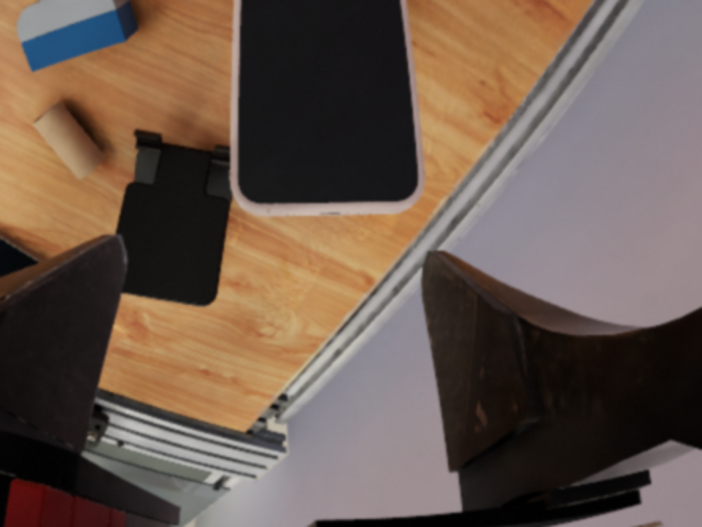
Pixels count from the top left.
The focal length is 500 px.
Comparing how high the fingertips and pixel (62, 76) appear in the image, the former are lower.
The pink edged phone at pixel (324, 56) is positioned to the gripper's right.
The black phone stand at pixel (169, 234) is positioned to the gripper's left.
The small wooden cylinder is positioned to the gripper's left.
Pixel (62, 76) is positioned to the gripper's left.
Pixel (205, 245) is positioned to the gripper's left.
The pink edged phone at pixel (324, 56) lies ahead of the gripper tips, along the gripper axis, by 8.6 centimetres.
